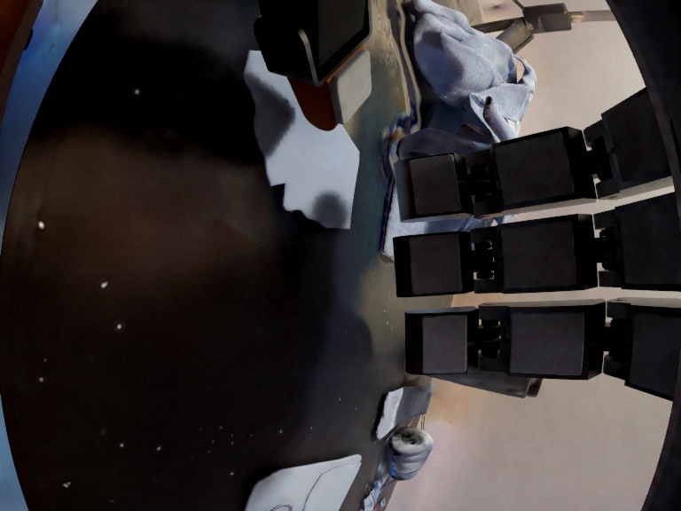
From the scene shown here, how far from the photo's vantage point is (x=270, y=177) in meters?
0.13

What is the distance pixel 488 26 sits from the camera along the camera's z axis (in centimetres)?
28.3

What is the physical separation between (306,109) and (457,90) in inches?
5.86

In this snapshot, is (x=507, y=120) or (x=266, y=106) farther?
(x=507, y=120)

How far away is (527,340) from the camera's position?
11.4cm

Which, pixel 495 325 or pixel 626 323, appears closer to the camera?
pixel 626 323

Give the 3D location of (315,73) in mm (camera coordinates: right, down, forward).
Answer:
(-8, -55, 85)

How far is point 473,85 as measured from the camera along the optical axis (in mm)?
205

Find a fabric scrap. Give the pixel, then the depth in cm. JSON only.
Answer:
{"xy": [393, 410], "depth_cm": 27.2}

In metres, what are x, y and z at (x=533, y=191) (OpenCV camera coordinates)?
(0.080, -0.027, 0.115)

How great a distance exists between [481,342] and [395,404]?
6.69 inches

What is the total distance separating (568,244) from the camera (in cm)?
10.6

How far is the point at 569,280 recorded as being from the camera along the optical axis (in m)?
0.10

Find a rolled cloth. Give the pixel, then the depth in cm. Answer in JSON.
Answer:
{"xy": [400, 452], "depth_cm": 27.2}

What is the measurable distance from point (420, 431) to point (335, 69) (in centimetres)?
33.6

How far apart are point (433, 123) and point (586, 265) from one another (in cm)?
16.7

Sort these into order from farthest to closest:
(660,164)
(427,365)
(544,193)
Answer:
(427,365)
(544,193)
(660,164)

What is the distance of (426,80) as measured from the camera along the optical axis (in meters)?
0.21

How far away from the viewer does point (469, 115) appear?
8.51 inches
